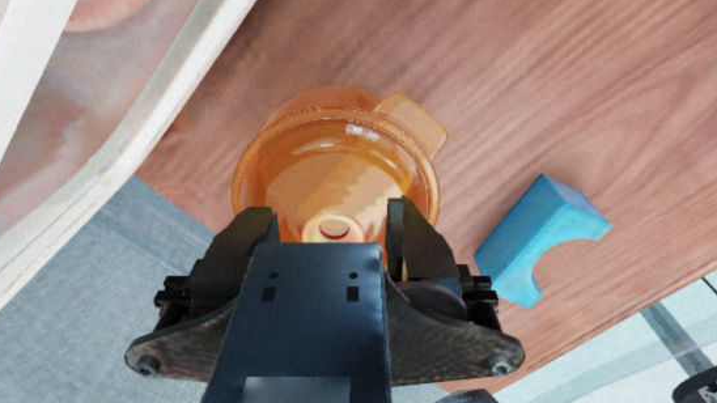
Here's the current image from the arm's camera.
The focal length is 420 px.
For this image, determine the depth of the blue arch block at (541, 217). In metres, please.
Answer: 0.199 m.
For this image, determine the depth of point (178, 364). In metres, please.
Answer: 0.112 m.
For this image, determine the depth of the orange clear container at (435, 132). In metres, please.
Answer: 0.161 m.
For this image, determine the depth of point (492, 13). In metres, please.
Answer: 0.173 m.
For this image, determine the depth of point (686, 46). In metres, please.
Answer: 0.180 m.
For this image, determine the depth of point (679, 223). In metres, please.
Answer: 0.230 m.
Would point (313, 391) be more than 0.03 m from the camera in this shot? True or false?
Answer: True.
